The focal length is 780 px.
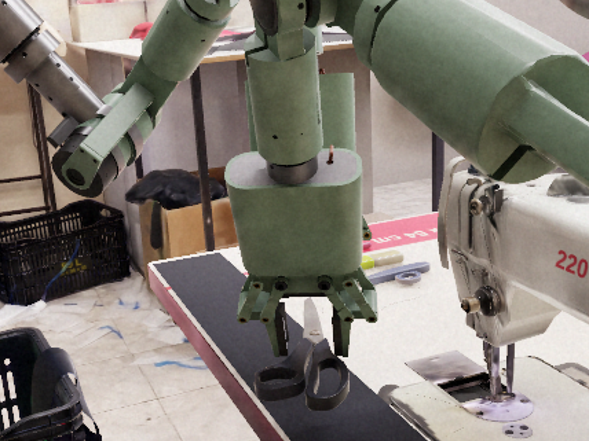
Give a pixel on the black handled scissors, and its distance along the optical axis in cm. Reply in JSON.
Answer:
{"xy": [310, 337], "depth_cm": 72.5}

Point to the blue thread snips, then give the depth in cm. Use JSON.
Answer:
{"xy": [408, 271], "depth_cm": 107.7}

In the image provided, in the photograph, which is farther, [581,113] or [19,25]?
[19,25]

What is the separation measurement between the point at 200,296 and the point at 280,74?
23.51 inches

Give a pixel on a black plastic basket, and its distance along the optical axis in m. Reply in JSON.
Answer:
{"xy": [68, 426], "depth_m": 1.162}

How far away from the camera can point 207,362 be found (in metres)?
0.926

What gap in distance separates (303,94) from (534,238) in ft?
0.721

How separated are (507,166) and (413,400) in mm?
456

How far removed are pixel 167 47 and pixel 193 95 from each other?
1.526 m

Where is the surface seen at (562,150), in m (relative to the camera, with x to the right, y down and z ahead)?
(0.099, -0.026, 0.298)

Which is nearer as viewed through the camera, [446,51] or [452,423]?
[446,51]

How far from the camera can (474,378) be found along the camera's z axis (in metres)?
0.811

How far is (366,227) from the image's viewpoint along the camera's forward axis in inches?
28.43

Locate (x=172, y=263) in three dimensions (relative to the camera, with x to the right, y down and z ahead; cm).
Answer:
(-18.6, 6.5, 118.1)

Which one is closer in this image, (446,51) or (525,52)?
(525,52)

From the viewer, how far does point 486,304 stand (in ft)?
2.173

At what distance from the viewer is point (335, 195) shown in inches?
21.93

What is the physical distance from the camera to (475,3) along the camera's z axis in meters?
0.368

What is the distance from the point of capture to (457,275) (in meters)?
0.731

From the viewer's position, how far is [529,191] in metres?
0.636
